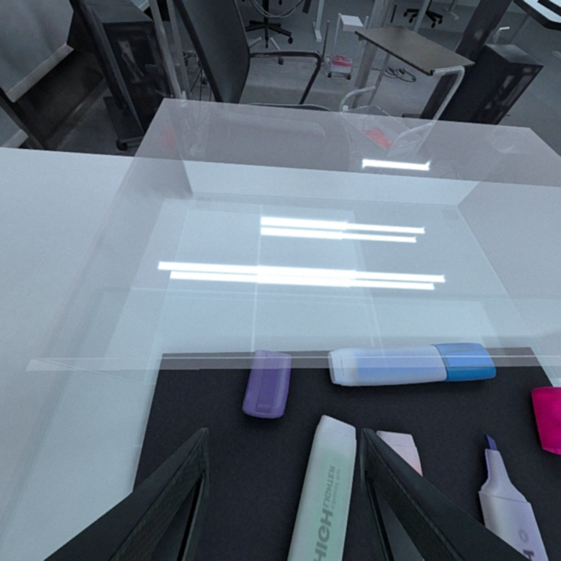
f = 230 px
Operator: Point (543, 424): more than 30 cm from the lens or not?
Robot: no
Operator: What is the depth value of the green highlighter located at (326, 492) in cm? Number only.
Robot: 12.1
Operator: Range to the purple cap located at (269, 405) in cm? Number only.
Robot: 13.6
